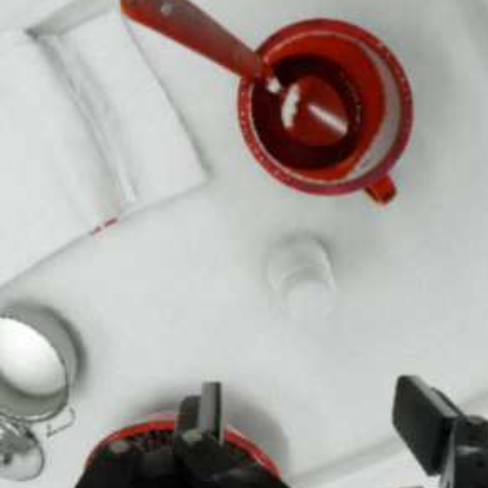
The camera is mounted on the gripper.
width of the white container in scene ... 4 cm
the red utensil distance from viewpoint ... 13 cm
the white container depth from viewpoint ... 26 cm
